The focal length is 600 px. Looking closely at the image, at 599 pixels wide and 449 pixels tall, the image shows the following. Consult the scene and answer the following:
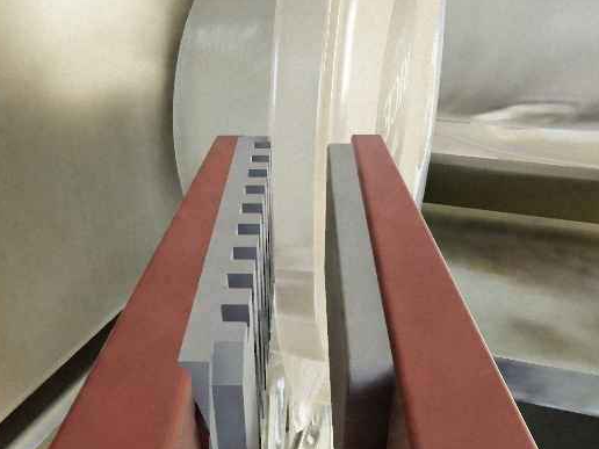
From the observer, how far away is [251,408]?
0.145 feet

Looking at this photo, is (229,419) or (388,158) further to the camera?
(388,158)

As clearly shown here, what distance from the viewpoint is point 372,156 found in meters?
0.07

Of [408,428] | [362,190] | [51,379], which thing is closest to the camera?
[408,428]

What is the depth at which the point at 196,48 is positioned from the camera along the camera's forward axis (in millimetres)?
238

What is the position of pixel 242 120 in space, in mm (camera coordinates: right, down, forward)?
(-23, -41, 235)

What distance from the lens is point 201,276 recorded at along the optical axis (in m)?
0.04

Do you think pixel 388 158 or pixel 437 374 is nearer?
pixel 437 374

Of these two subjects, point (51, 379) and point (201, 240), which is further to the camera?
point (51, 379)

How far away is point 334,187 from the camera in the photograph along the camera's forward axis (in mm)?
61

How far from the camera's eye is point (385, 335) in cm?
4.1

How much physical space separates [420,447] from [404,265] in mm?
18

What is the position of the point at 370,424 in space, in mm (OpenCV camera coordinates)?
(5, 13, 40)

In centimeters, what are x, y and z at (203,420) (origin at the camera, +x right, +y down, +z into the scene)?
(-0.6, 1.3, 3.8)

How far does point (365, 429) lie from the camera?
0.131 feet

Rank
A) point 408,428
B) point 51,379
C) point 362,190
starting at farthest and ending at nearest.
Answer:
1. point 51,379
2. point 362,190
3. point 408,428

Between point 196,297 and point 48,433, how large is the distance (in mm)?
202

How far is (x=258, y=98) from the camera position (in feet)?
0.76

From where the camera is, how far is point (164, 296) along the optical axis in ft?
0.14

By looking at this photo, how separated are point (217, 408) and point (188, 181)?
21.8cm

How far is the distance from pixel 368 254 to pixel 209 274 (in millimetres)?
13

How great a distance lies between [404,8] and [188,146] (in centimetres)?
14.6

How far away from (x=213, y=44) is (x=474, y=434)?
0.738 feet
